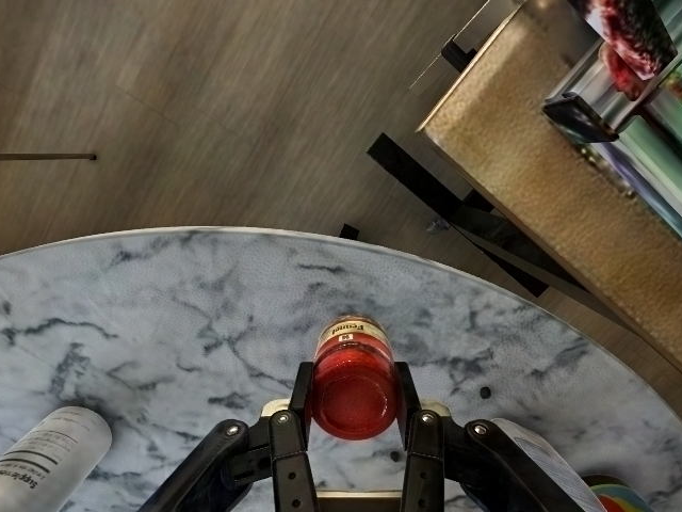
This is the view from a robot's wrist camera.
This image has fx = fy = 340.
distance from camera to the small white bottle at (71, 458)?
A: 228 millimetres
B: 487 millimetres
A: 228 millimetres
distance from camera to the red jar at (369, 332)?
A: 183 millimetres
B: 100 millimetres
A: 183 millimetres
distance from camera to point (436, 410)?
A: 73 millimetres
B: 38 millimetres
C: 142 millimetres
D: 20 millimetres
C: 142 millimetres
distance from camera to point (378, 317)?
A: 133 millimetres
B: 244 millimetres
B: 244 millimetres
distance from camera to point (600, 65)?
A: 418 millimetres
B: 198 millimetres
B: 198 millimetres
distance from camera to point (201, 485)?
A: 106 millimetres
B: 44 millimetres
C: 69 millimetres
A: 106 millimetres
